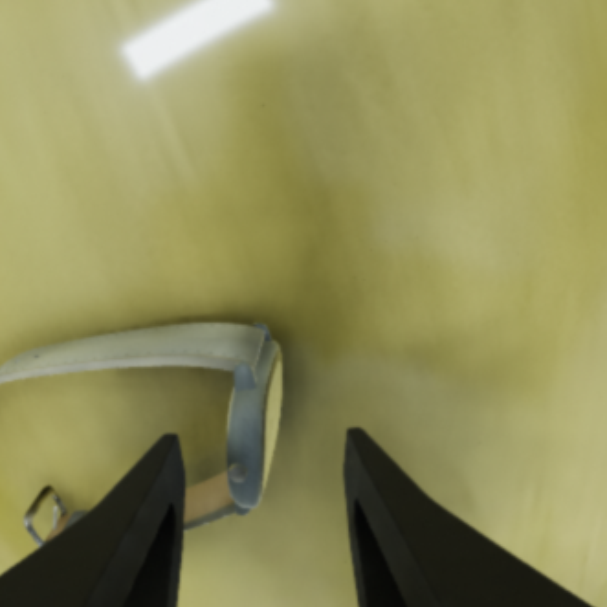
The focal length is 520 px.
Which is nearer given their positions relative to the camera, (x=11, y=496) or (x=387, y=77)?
(x=387, y=77)

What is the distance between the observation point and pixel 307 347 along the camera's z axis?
0.123 meters

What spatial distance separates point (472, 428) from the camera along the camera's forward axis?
0.456 ft

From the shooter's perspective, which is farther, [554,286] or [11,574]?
[554,286]

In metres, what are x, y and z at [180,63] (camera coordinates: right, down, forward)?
(-0.024, -0.048, 0.094)

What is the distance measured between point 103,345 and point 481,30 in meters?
0.106

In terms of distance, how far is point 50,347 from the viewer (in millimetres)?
113

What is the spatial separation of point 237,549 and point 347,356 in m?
0.079

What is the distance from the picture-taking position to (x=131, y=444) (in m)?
0.133

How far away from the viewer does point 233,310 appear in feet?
0.387

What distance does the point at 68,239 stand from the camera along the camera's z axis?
107 mm

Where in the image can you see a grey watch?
(259, 378)

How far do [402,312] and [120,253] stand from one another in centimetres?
6.6

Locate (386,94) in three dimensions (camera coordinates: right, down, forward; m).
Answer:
(0.018, -0.043, 0.100)

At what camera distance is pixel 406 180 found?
108 millimetres

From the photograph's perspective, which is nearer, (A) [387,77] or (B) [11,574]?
(B) [11,574]

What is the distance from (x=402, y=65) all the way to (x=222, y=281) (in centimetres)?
6.1

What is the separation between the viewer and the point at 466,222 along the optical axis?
113mm
